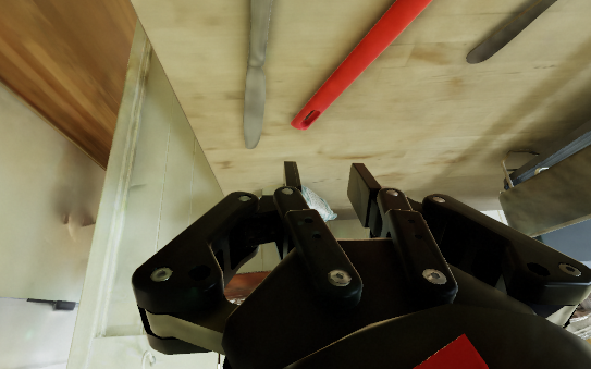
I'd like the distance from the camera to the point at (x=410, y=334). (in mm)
42 millimetres
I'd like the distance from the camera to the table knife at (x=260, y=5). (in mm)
196 millimetres
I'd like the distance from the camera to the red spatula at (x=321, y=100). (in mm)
278 millimetres
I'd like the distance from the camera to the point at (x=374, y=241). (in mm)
102 millimetres
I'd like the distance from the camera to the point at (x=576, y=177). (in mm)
306 millimetres
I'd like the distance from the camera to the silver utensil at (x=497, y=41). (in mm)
239 millimetres
